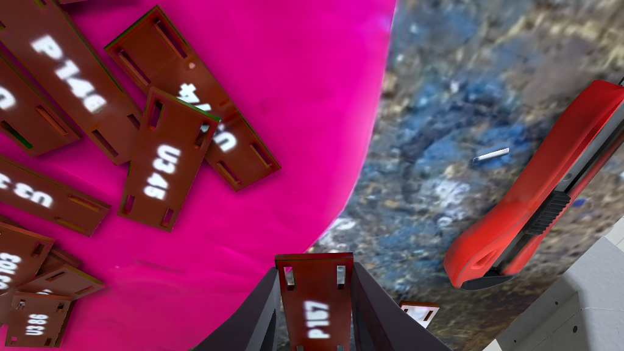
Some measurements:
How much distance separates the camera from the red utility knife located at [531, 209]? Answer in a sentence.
The red utility knife located at [531, 209] lies at roughly 14.1 cm from the camera.
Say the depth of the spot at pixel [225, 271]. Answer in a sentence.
Seen from the camera, the spot at pixel [225, 271] lies at a depth of 18.5 cm.
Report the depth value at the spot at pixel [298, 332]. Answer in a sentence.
The distance from the camera to the spot at pixel [298, 332] is 12.8 cm.
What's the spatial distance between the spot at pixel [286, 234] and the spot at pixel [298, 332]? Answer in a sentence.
The spot at pixel [286, 234] and the spot at pixel [298, 332] are 5.5 cm apart.
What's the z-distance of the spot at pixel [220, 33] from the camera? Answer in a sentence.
The range from the camera to the spot at pixel [220, 33] is 10.9 cm.
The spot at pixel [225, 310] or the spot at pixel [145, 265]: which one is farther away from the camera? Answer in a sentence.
Between the spot at pixel [225, 310] and the spot at pixel [145, 265], the more distant from the lens is the spot at pixel [225, 310].
